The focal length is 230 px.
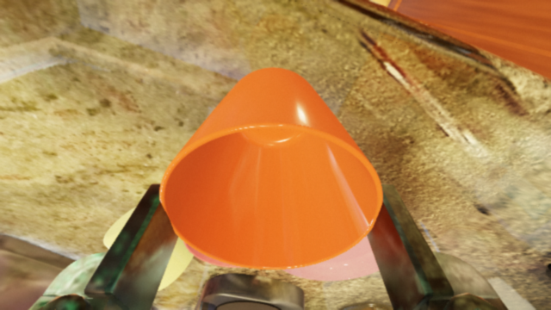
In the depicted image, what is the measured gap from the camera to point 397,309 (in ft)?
0.221

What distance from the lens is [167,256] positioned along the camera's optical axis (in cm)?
8.0

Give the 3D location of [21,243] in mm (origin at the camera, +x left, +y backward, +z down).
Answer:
(384, -342, 133)

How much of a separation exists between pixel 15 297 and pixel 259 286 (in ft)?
1.205

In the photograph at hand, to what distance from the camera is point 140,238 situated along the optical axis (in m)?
0.064

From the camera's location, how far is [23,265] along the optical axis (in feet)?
1.123

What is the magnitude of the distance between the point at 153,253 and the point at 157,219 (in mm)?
10

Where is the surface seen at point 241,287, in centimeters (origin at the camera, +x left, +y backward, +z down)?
(5.7, -38.3, 22.3)

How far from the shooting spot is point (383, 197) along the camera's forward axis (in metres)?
0.077

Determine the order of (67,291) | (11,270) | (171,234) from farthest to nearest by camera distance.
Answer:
(11,270) → (171,234) → (67,291)

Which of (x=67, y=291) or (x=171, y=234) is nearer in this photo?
(x=67, y=291)

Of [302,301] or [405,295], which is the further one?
[302,301]

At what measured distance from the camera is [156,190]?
7.9 centimetres

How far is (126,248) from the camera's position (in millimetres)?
62

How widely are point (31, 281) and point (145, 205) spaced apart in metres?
0.472

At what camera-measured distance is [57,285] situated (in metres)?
0.057
